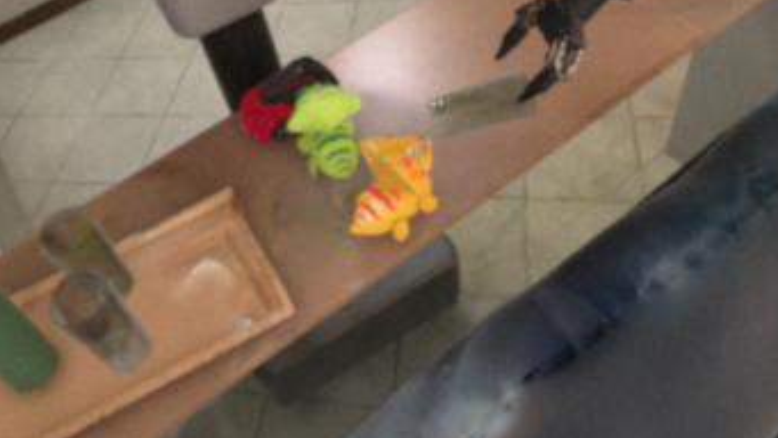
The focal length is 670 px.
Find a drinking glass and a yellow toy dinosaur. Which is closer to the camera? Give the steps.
Drinking glass: pixel (443, 117), depth ≈ 93.7 cm
Yellow toy dinosaur: pixel (400, 167), depth ≈ 80.0 cm
Depths: 80.0 < 93.7
Closer to the camera: yellow toy dinosaur
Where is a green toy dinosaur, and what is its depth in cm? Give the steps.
Pixel: (334, 153)
Edges: (325, 82), (325, 173)
Size in pixels = 173 − 82 = 91 px
Physical size ≈ 12.6 cm
Distance = focal length × physical size ÷ size in pixels = 670 × 12.6 ÷ 91 = 92.8 cm
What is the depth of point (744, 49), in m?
1.571
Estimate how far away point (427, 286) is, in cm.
158.7
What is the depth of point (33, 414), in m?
0.802
